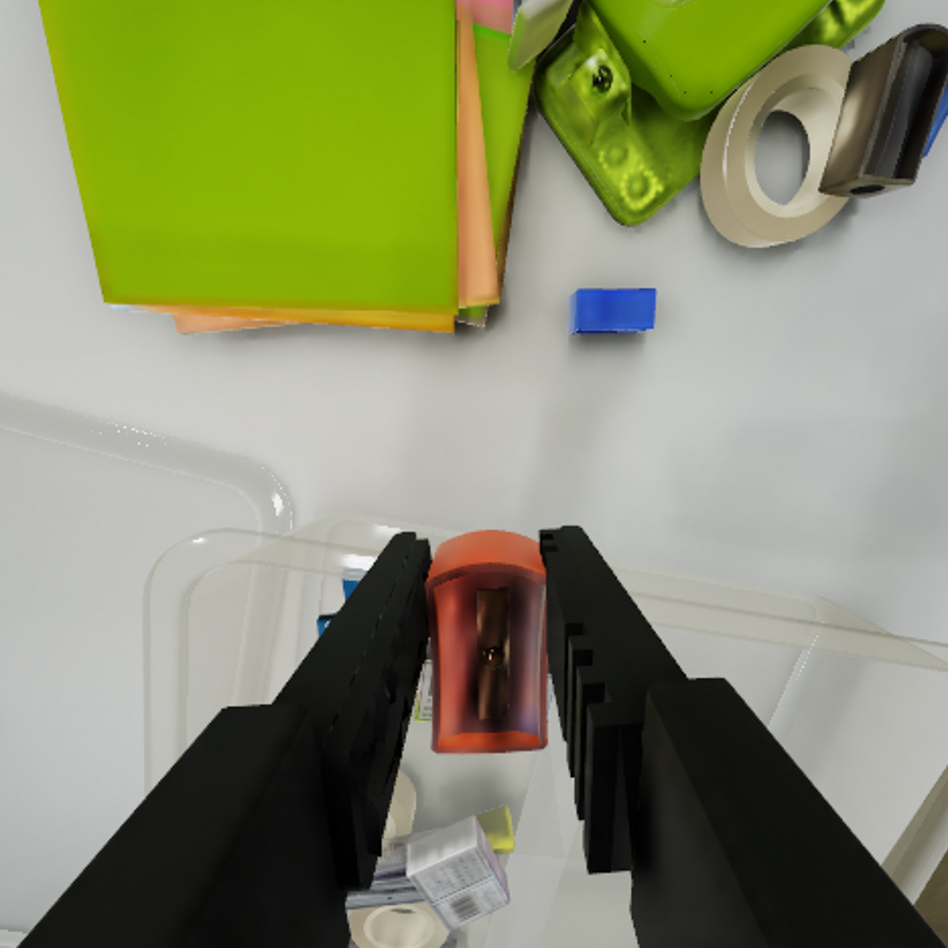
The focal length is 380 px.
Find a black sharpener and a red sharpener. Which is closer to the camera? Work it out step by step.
Black sharpener: at (879, 161), depth ≈ 10.6 cm
Red sharpener: at (478, 691), depth ≈ 6.2 cm
Comparison: 6.2 < 10.6
Closer to the camera: red sharpener
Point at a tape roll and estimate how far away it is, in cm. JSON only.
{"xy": [729, 208], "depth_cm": 11.7}
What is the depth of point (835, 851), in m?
0.018
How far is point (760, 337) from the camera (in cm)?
14.2
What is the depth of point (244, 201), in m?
0.105
